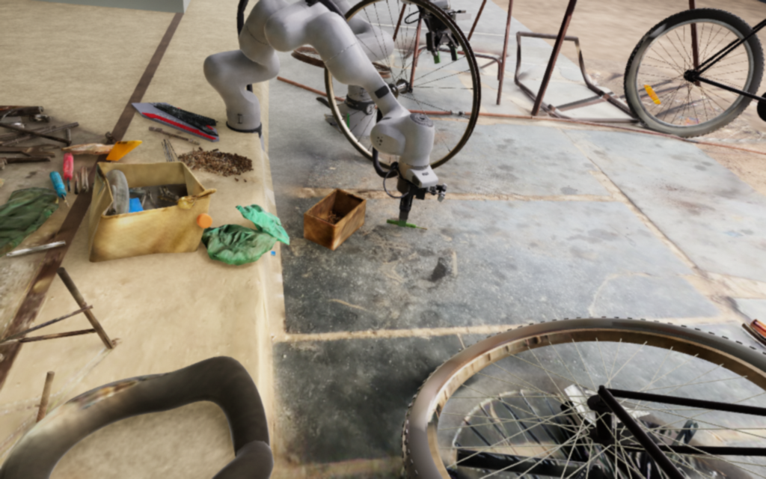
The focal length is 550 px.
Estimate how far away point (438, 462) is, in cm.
94.4
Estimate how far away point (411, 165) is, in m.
1.55
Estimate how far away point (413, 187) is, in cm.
160.2
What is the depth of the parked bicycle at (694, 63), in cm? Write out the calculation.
True size: about 59.7 cm
Edges: (694, 8), (694, 136)
Size in the image = 136 - 8 = 128 px
Distance from the camera = focal length * true size / size in the image = 550 * 59.7 / 128 = 256.5 cm
